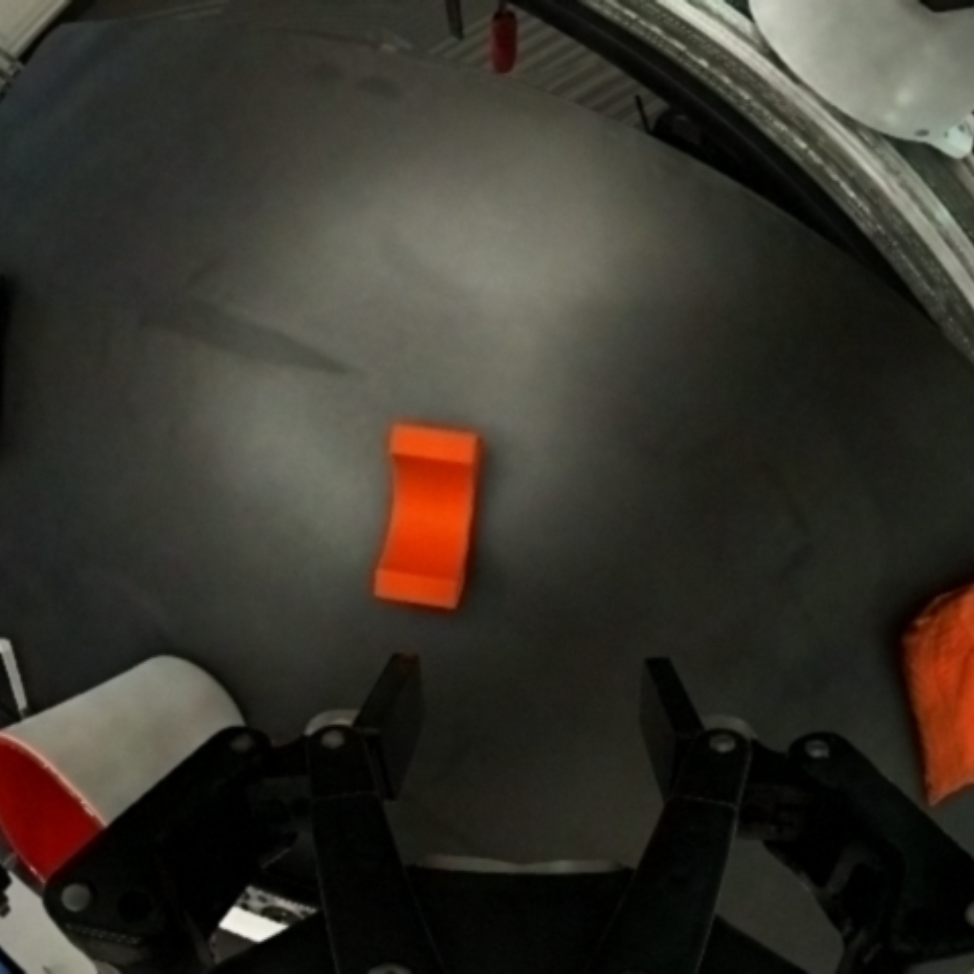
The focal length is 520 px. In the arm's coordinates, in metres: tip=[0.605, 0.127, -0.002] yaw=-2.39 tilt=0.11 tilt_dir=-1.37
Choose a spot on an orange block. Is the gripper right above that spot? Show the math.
Orange block: pixel (421, 457)
Going straight down, the gripper lands at: (524, 605)
Gap right in the picture ≈ -0.036 m
Gap up in the picture ≈ 0.061 m
Picture right, in the arm's axes = (cos(yaw), sin(yaw)) = (cos(-2.39), sin(-2.39)) = (-0.731, -0.683)
Picture up, in the arm's axes = (-sin(yaw), cos(yaw)) = (0.683, -0.731)
Move = gap right × picture right + gap up × picture up = -0.036 × (-0.731, -0.683) + 0.061 × (0.683, -0.731) = (0.068, -0.020) m
Goal = tip + move = (0.605, 0.127) + (0.068, -0.020) = (0.673, 0.107) m
Length of the move = √(0.068² + (-0.020)²) = 0.071 m
Lined up (within 0.02 m)? 0.071 ≥ 0.02, so no
